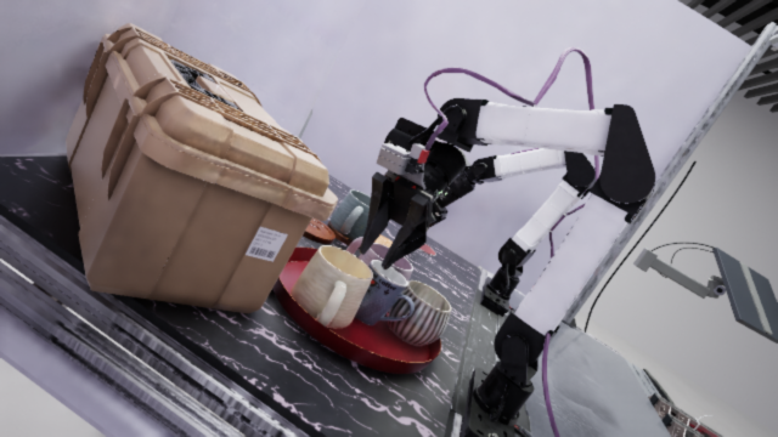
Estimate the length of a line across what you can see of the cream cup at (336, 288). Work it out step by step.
Actual span: about 9.7 cm
Endpoints: (305, 267), (360, 304)
Span in the image = sqrt((360 - 305)^2 + (304 - 267)^2) = 66 px
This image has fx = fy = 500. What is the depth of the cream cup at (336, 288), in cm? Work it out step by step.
Depth = focal length * actual span / span in the image = 500 * 9.7 / 66 = 73.5 cm
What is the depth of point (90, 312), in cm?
55.4
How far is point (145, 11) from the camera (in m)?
0.83
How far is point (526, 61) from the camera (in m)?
1.47
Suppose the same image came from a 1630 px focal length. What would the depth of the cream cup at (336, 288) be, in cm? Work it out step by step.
Depth = focal length * actual span / span in the image = 1630 * 9.7 / 66 = 239.6 cm
